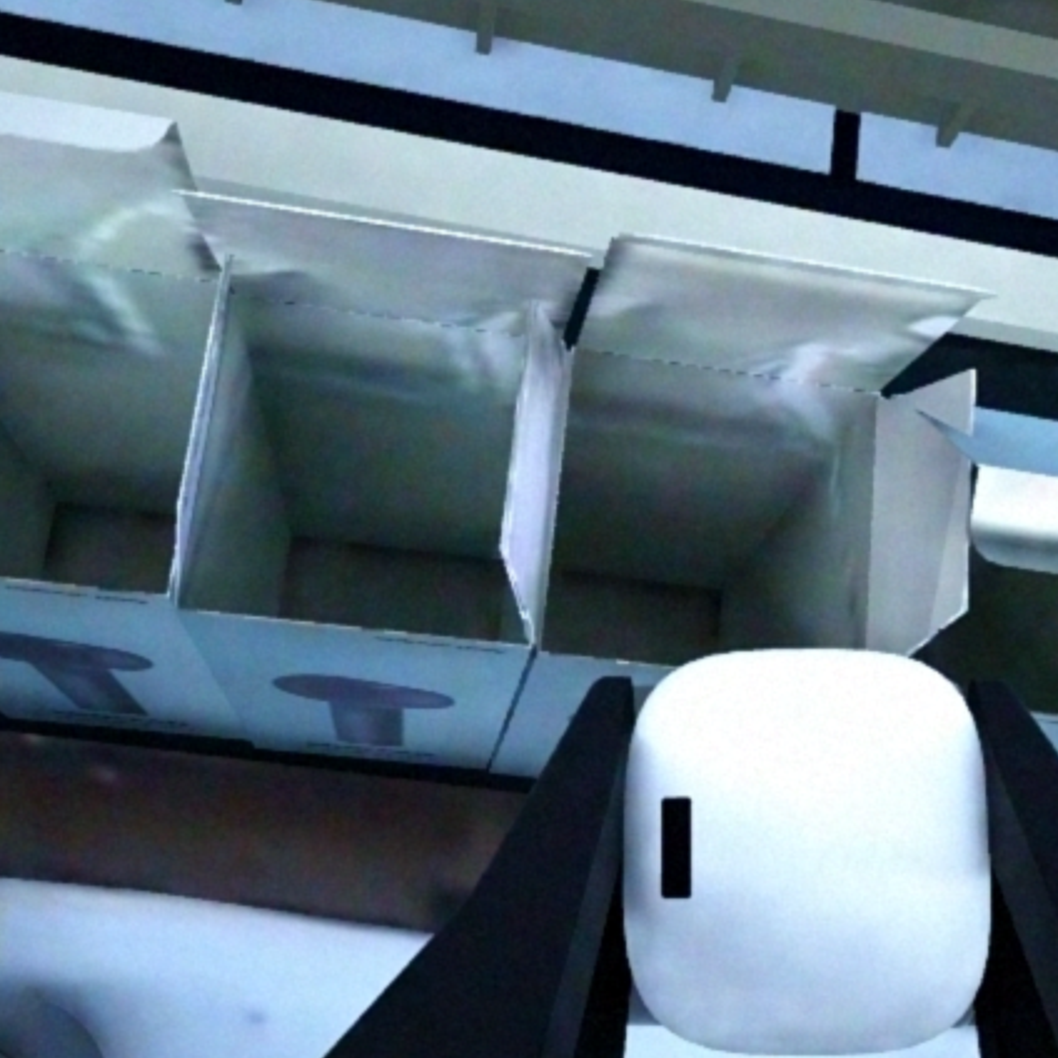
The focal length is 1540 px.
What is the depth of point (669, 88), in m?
0.54
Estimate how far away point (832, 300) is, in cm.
28.2
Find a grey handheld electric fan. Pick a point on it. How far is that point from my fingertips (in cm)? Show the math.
Where the fingertips would meet: at (799, 721), depth ≈ 14.0 cm
Grey handheld electric fan: at (844, 857), depth ≈ 12.3 cm
Ahead = object depth − fingertip depth = 12.3 − 14.0 = -1.7 cm
Right of the fingertips ≈ 0.3 cm
Down from the fingertips ≈ 0.9 cm
Distance = √(ahead² + right² + down²) = √((-1.7)² + 0.3² + 0.9²) = 1.9 cm
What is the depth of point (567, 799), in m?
0.12
